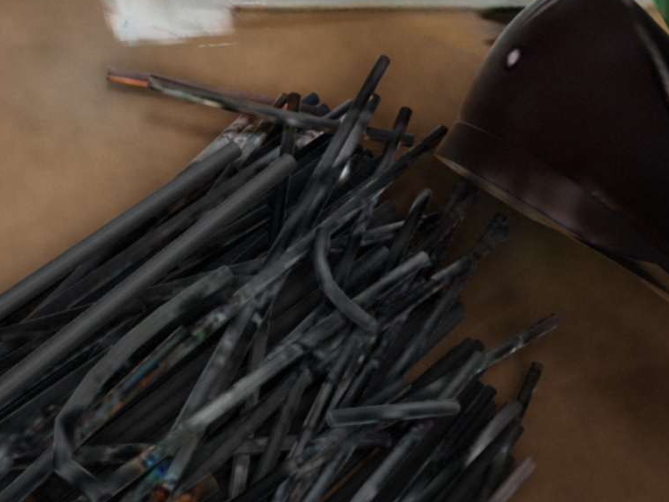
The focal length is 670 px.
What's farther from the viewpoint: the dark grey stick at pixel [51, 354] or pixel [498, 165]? Pixel [498, 165].
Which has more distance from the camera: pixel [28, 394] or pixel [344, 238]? Pixel [344, 238].
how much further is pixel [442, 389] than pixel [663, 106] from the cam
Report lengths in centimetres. Roughly 3.6 centimetres.
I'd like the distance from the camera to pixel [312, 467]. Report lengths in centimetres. Roughly 20.1 centimetres.
